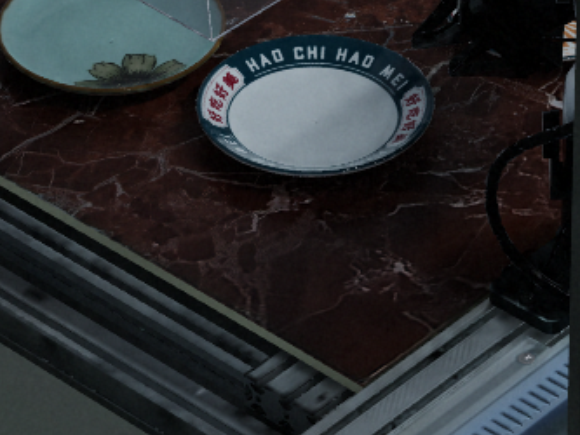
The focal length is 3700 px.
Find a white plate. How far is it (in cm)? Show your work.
Pixel: (337, 80)
Endpoints: (196, 106), (433, 106)
Span in the image = 433 - 196 = 237 px
True span ~ 20.1 cm
Depth = focal length * true span / span in the image = 3700 * 20.1 / 237 = 313.8 cm
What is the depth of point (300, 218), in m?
3.06
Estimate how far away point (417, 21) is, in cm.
329.1
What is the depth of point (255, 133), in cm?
314.3
